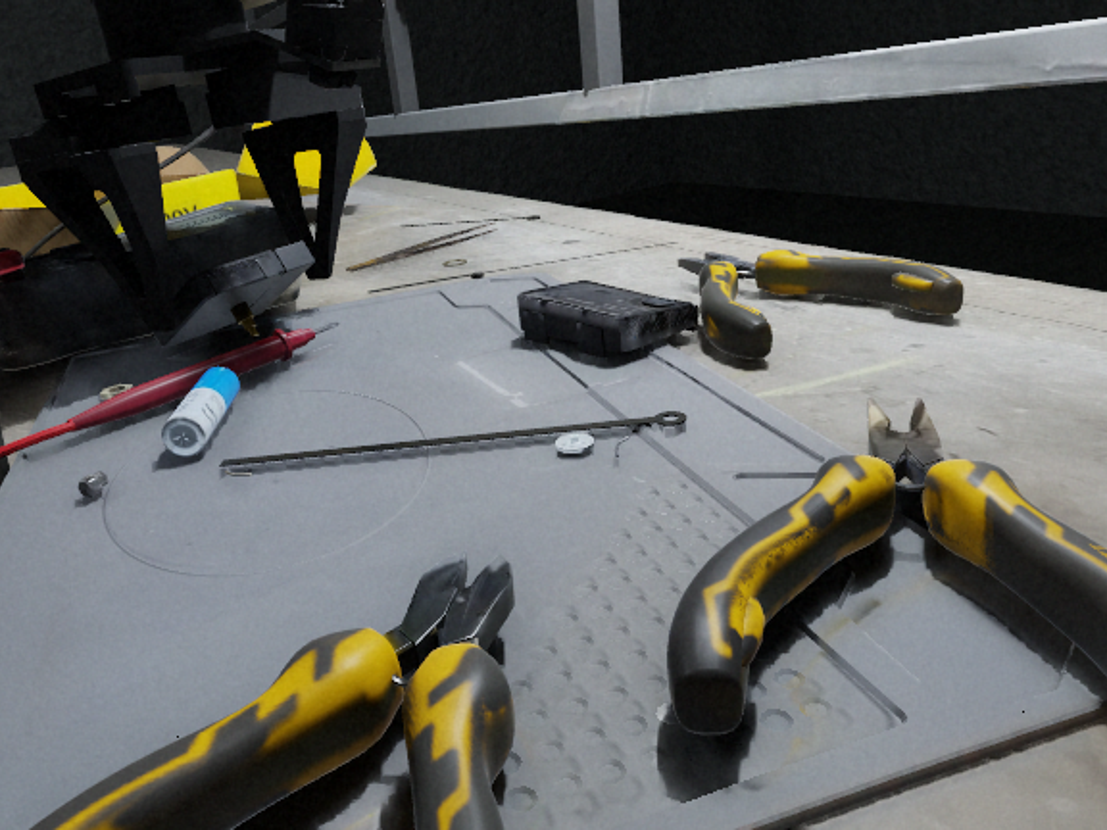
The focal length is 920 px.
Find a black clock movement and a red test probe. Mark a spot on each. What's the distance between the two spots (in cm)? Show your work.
Black clock movement: at (571, 306), depth ≈ 34.4 cm
Red test probe: at (133, 398), depth ≈ 32.6 cm
Offset across the image ≈ 16.1 cm
Depth offset = 34.4 − 32.6 = 1.8 cm
Distance = √(offset across the image² + depth offset²) = √(16.1² + 1.8²) = 16.2 cm
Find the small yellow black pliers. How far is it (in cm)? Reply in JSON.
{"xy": [917, 285], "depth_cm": 34.5}
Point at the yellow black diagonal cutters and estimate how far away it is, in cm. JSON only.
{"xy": [268, 765], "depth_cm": 14.1}
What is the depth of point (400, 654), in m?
0.16
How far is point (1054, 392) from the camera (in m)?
0.28
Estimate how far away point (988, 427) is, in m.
0.26
